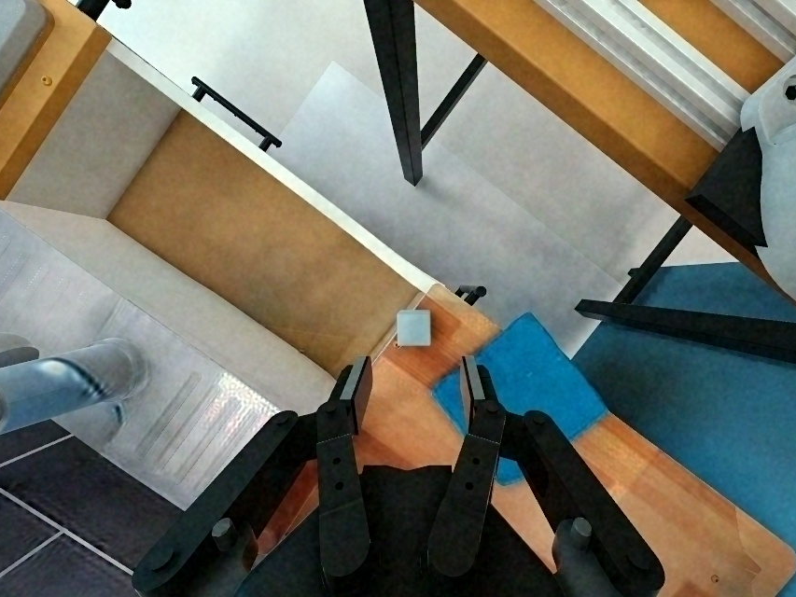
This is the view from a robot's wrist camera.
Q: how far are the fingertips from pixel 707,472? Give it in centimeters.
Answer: approx 42.0 centimeters
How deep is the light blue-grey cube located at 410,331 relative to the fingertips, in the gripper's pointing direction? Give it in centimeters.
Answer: I'd say 4.7 centimeters.
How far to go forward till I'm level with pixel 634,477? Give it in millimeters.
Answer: Something like 27 millimeters.
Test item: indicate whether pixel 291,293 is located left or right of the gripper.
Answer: Pretty sure it's left.
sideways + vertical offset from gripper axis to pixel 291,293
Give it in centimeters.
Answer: The gripper should go 15.0 centimeters left and 2.2 centimeters down.
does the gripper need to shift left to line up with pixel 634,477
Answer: no
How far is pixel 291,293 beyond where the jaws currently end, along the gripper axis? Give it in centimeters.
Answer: 17.3 centimeters forward.
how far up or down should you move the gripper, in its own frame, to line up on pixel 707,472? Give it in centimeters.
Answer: The gripper should go 22.4 centimeters down.
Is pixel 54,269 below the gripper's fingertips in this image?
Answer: No.
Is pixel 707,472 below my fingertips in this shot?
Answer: Yes.
